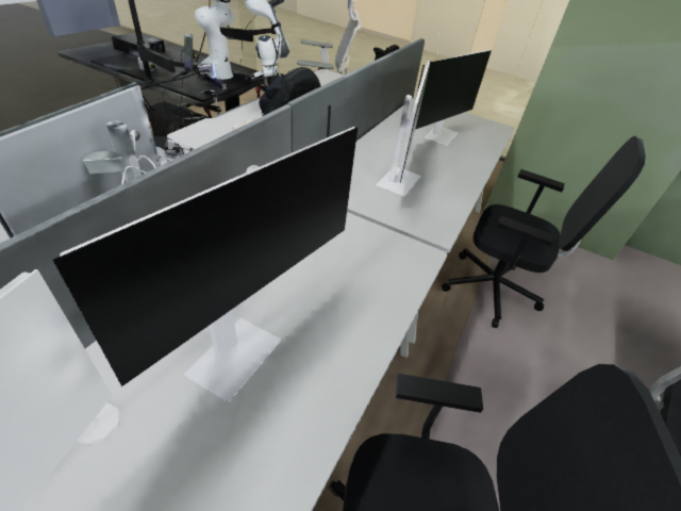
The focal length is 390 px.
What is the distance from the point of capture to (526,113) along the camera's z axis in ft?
8.53

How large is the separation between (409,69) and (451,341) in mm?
1794

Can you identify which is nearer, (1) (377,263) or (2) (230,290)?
(2) (230,290)

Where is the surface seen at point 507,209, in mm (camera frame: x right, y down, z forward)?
(1024, -285, 2345)

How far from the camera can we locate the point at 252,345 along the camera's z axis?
47.73 inches

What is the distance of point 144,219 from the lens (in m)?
0.69

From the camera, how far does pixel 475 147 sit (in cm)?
239.0

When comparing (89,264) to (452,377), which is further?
(452,377)

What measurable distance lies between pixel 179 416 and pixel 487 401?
147.4cm

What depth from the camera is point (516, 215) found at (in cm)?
230.3

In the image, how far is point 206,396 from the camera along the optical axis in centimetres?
108.7

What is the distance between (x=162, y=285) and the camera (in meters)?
0.80

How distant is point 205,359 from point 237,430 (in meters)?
0.24

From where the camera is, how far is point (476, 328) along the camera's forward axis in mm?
2251

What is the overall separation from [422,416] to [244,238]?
4.454 feet

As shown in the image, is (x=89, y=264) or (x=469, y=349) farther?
(x=469, y=349)

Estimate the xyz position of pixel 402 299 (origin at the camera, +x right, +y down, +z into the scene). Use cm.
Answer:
(22.6, 15.9, 140.2)
